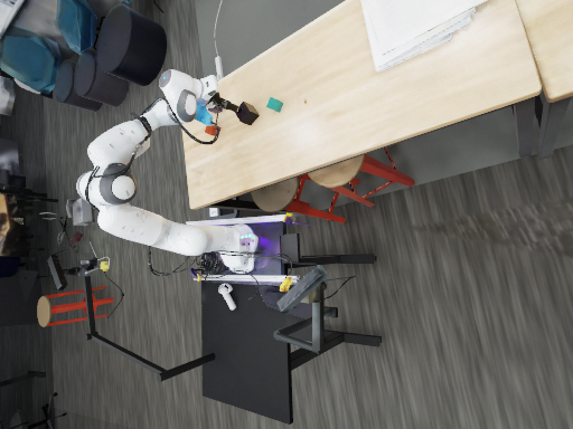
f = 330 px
**Question:** How far does the stool located at <364, 163> lie from the point of view of this shot? (Unit: meters) Use a full sentence.
**Answer:** In camera coordinates, the stool located at <364, 163> has a depth of 1.56m.

**Question:** Please report the distance between the lens and pixel <562, 278>. (Unit: meters) Use a full sentence.
**Answer:** Seen from the camera, pixel <562, 278> lies at a depth of 1.64m.

**Question:** What's the range from the camera to the black cube located at <250, 112>? (Unit: meters) Use a full sentence.
**Answer:** The distance between the camera and the black cube located at <250, 112> comes out to 1.45m.

**Question:** Straight-line distance, the stool located at <364, 163> to the black cube located at <250, 112>? (Unit: meters) Use a full sentence.
**Answer:** The 3D distance between the stool located at <364, 163> and the black cube located at <250, 112> comes to 0.58m.

**Question:** farther from camera: pixel <383, 49> or pixel <284, 159>? Use a full sentence.
**Answer:** Seen from the camera, of pixel <383, 49> and pixel <284, 159> the further one is pixel <284, 159>.

**Question:** What is the Euclidean distance between pixel <383, 49> and pixel <562, 278>? (Unit: meters) Tell me briefly.
**Answer:** Taking depth into account, pixel <383, 49> and pixel <562, 278> are 1.45m apart.

**Question:** What's the straight distance from pixel <213, 280> over to pixel <524, 159>? (Unit: meters) Tell me briefly.
**Answer:** The distance separating pixel <213, 280> and pixel <524, 159> is roughly 1.73m.

